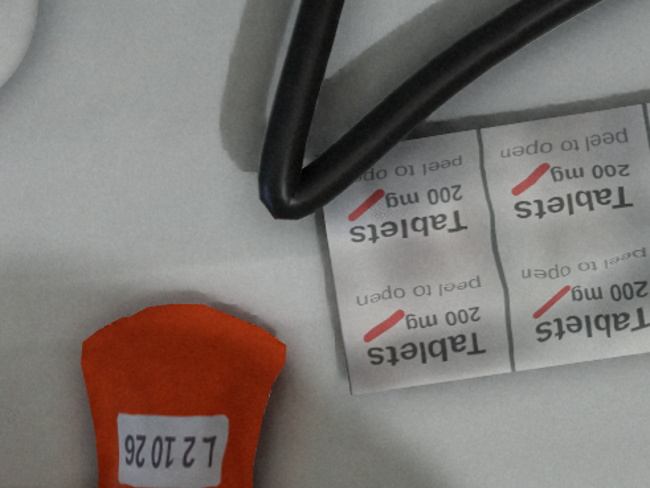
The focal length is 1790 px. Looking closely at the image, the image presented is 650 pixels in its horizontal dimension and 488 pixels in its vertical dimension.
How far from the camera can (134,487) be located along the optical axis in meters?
0.257

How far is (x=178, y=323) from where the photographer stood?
26.6cm

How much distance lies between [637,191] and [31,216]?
9.1cm

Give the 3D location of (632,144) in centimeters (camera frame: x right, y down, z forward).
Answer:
(4.5, -1.5, 26.2)

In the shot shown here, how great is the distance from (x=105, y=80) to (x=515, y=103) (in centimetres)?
6.3

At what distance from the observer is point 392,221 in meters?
0.263

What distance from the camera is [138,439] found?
10.19 inches

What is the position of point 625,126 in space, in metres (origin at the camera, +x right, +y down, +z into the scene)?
(0.044, -0.017, 0.263)

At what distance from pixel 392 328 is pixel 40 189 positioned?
5.8cm

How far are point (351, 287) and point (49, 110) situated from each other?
0.055 metres

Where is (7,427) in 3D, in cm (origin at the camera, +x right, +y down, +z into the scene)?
(-4.8, 2.8, 27.2)

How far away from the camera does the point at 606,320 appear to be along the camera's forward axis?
261mm

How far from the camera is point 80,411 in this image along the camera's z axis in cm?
27.1

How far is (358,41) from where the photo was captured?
0.271m

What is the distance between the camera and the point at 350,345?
26.3cm

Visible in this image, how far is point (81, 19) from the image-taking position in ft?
0.903

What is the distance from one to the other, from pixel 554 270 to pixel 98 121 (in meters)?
0.073

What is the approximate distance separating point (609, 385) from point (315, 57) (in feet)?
0.214
